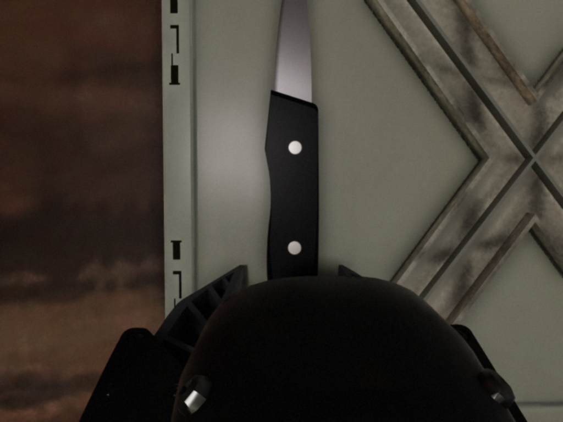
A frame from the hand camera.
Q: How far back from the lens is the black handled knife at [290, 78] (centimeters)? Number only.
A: 17.2
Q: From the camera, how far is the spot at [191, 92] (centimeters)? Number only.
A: 17.7
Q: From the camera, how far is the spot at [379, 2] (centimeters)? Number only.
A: 16.9
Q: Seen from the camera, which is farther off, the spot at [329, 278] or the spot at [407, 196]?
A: spot at [407, 196]
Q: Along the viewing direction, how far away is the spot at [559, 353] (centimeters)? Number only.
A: 18.4
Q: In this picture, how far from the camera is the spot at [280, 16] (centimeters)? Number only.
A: 17.1
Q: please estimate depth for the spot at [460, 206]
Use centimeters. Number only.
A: 17.8
